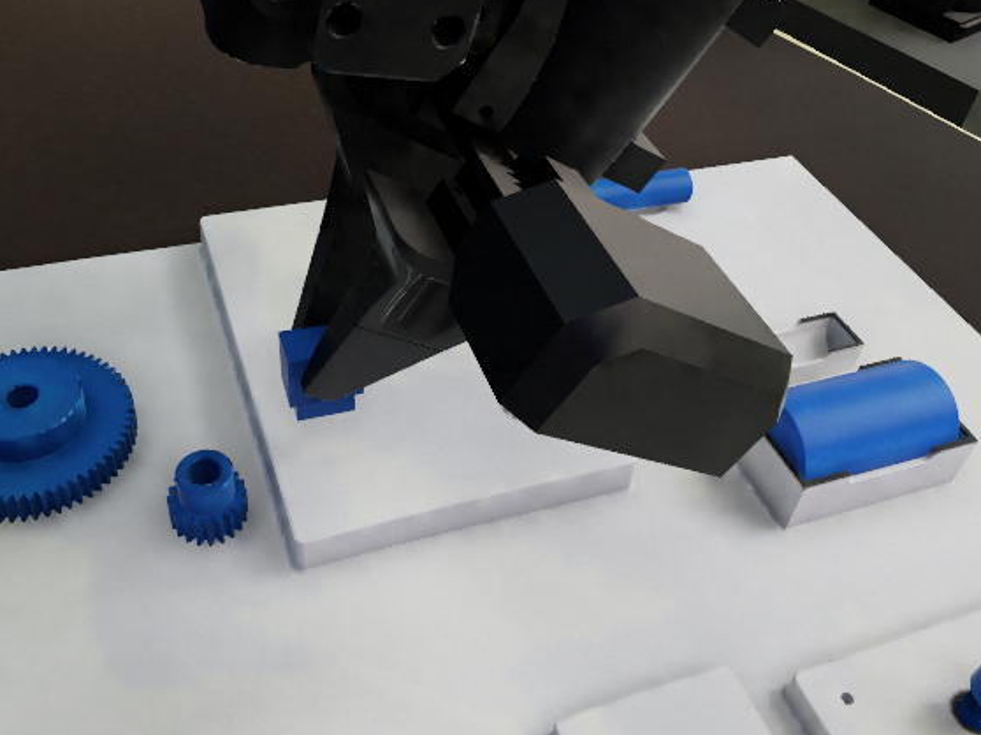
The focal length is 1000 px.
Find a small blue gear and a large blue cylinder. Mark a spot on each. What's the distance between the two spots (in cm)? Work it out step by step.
Small blue gear: pixel (210, 494), depth ≈ 27.3 cm
Large blue cylinder: pixel (834, 436), depth ≈ 29.5 cm
Gap in the image plane ≈ 17.9 cm
Depth gap = 29.5 - 27.3 = 2.2 cm
Total distance = √(gap in the image plane² + depth gap²) = √(17.9² + 2.2²) = 18.0 cm
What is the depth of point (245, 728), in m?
0.246
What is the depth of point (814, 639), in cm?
27.8
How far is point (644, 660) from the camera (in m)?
0.269
